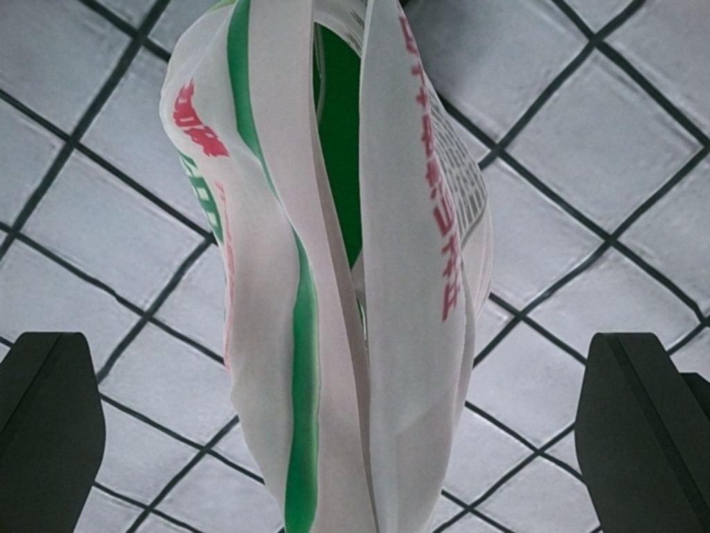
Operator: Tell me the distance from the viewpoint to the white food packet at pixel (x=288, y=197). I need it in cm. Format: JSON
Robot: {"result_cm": 8.4}
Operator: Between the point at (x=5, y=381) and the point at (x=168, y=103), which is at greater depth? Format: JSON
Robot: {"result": "point at (x=168, y=103)"}
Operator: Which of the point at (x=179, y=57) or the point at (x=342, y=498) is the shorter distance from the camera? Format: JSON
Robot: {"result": "point at (x=342, y=498)"}
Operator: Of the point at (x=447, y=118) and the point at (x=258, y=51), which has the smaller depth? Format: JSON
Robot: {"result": "point at (x=258, y=51)"}
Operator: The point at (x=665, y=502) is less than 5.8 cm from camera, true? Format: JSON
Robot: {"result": false}
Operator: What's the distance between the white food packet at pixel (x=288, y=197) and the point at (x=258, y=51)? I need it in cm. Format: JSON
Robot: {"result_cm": 1.6}
